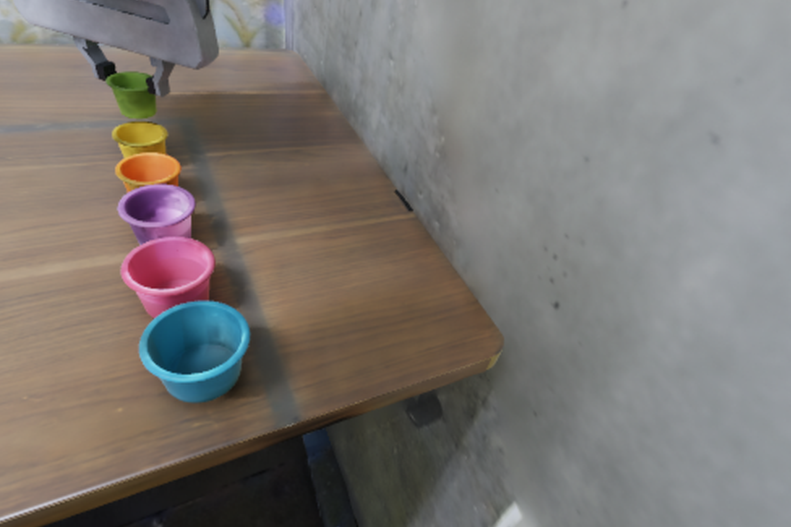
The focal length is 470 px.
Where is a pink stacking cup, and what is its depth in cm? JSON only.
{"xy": [162, 279], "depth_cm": 43.4}
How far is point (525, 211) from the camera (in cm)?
41.2
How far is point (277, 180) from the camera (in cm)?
58.8
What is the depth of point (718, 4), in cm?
25.1
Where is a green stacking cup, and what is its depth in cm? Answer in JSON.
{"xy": [127, 101], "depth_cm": 52.1}
